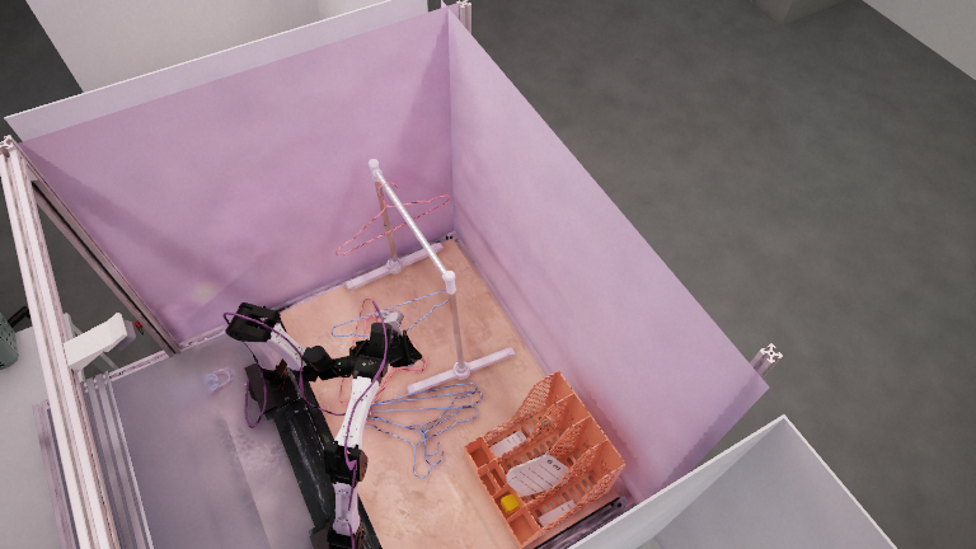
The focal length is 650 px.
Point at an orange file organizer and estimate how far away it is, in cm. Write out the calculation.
Position in the image: (489, 465)
Opposite edges: (513, 416), (577, 512)
Apparent span = √((577 - 513)² + (512 - 416)²) = 115 px
Physical span ≈ 33.8 cm
Distance = focal length × physical span / apparent span = 650 × 33.8 / 115 = 191.0 cm
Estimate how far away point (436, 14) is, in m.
1.749
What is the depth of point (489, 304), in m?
2.360
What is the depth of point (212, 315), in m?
2.231
